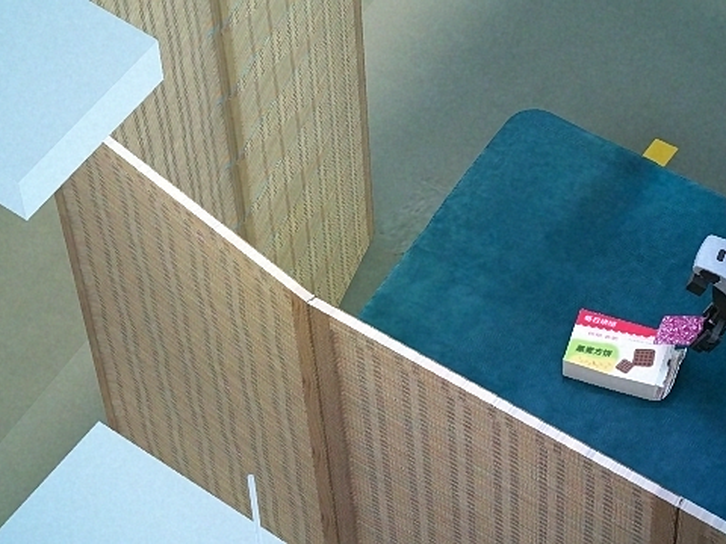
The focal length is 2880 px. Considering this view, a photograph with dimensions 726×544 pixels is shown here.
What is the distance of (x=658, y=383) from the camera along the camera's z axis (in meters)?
4.44

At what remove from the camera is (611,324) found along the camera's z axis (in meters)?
4.50

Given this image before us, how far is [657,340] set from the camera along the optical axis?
442.9 cm

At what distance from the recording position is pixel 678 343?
4.41 meters

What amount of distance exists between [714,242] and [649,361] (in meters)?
0.29

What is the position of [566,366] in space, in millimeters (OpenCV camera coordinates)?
(317, 147, 4483)

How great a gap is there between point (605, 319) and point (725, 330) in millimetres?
246

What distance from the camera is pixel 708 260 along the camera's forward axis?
13.870 feet

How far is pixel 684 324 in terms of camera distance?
14.530ft

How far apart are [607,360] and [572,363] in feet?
0.18

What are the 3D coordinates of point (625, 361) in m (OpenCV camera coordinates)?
(0.407, 0.140, 4.465)

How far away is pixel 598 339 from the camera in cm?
448.9

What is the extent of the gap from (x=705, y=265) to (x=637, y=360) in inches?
11.55

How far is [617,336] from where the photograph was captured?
4.49 meters

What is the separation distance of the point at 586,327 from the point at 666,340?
0.14 metres

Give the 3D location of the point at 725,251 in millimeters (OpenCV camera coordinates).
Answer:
(533, -30, 4236)

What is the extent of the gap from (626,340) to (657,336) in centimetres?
6.6

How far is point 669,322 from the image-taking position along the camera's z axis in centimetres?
444.5
